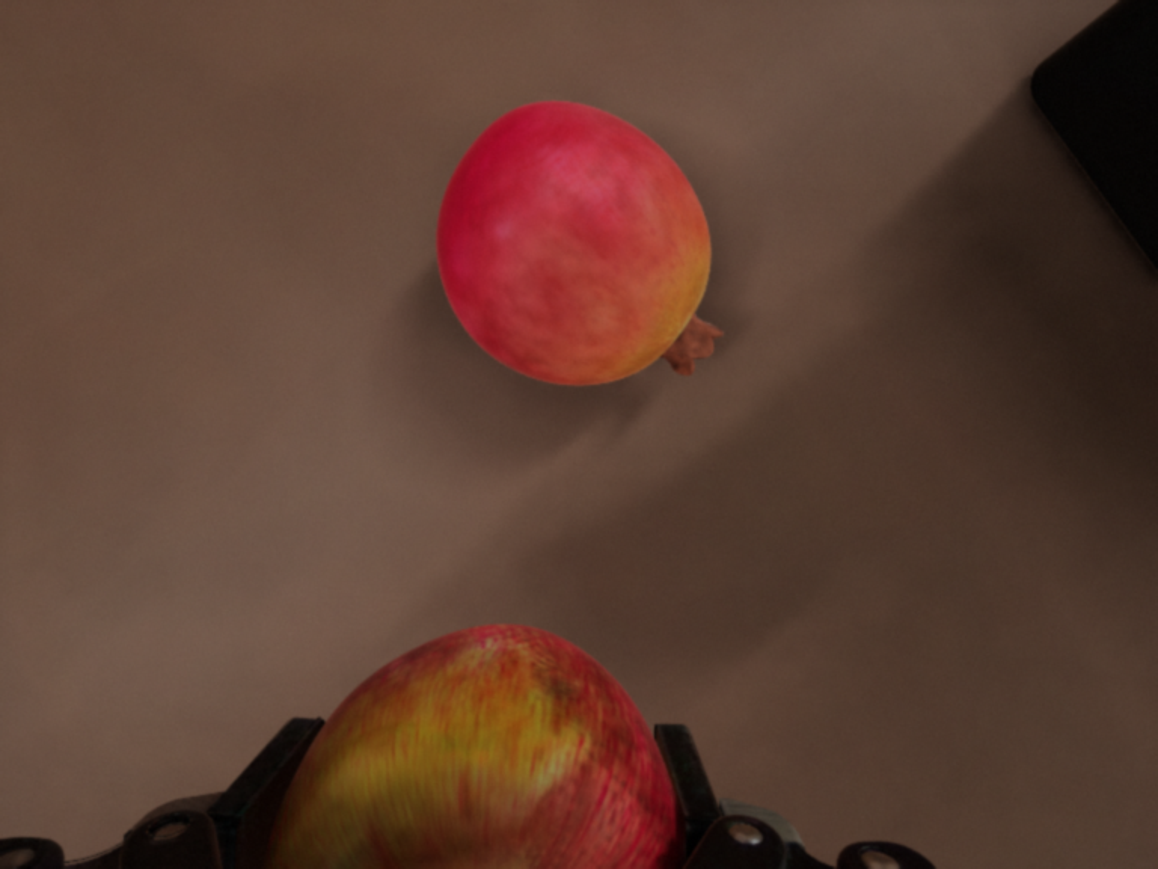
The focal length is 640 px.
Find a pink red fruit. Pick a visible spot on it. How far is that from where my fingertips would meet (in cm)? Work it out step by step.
Where the fingertips would meet: pixel (500, 750), depth: about 15.0 cm
Pink red fruit: pixel (557, 242), depth: about 15.5 cm
Forward = object depth - fingertip depth = 15.5 - 15.0 = 0.5 cm
Right of the fingertips: about 1.3 cm
Down from the fingertips: about -12.0 cm
Straight-line distance = sqrt(forward^2 + right^2 + down^2) = sqrt(0.5^2 + 1.3^2 + (-12.0)^2) = 12.1 cm
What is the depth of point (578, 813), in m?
0.096
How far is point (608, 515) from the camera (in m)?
0.230
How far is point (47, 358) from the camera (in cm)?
22.0
